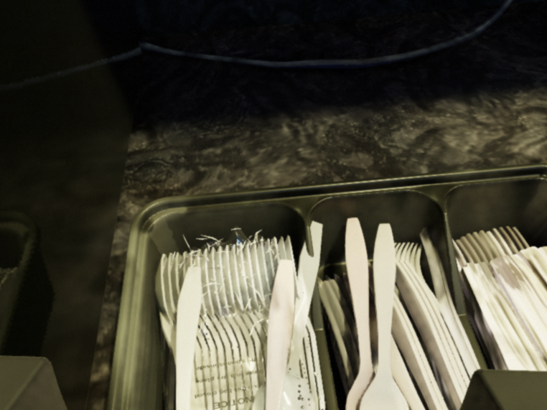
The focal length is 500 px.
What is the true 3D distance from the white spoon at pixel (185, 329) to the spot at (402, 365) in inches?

4.9

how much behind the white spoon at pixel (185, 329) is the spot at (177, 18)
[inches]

13.2

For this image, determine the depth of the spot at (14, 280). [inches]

9.0

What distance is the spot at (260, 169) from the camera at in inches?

18.0

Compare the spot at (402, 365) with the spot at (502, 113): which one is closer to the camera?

spot at (402, 365)

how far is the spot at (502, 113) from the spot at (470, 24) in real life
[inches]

6.9

